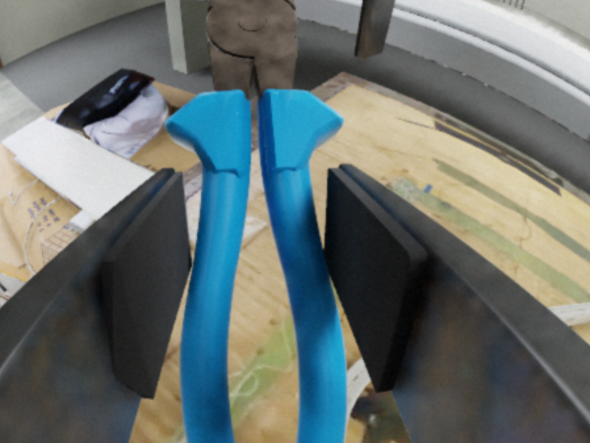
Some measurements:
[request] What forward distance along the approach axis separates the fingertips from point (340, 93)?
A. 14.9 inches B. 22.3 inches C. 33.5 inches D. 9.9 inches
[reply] D
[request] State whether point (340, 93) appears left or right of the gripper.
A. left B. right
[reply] B
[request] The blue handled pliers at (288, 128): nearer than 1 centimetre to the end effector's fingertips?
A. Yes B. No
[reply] B
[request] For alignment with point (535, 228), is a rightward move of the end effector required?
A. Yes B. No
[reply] A
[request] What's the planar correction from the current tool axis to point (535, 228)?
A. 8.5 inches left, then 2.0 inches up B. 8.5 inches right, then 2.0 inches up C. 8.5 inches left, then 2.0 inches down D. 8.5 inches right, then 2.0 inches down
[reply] D
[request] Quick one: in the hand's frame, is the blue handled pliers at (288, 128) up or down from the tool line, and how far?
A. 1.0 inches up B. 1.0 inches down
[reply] A
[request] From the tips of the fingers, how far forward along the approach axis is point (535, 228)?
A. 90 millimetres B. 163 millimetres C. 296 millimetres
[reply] A
